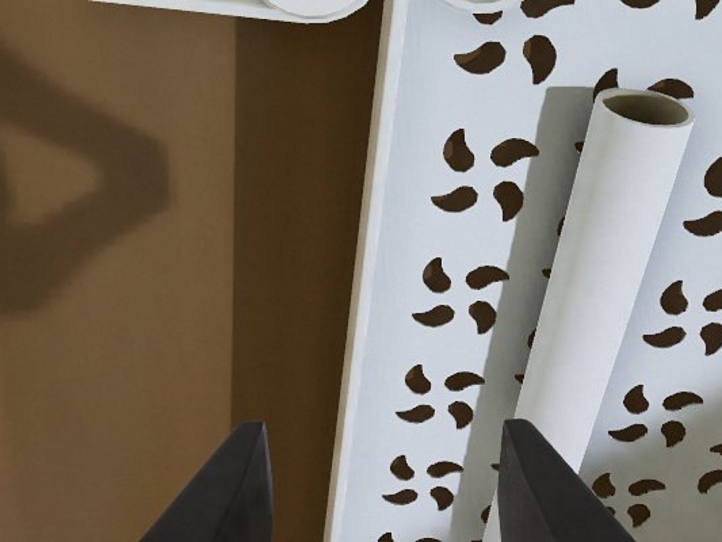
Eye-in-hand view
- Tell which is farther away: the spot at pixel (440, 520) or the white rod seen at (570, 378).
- The spot at pixel (440, 520) is the more distant one.
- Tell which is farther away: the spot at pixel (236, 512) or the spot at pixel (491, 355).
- The spot at pixel (491, 355) is the more distant one.
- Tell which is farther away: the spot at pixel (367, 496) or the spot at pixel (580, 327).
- The spot at pixel (367, 496) is the more distant one.
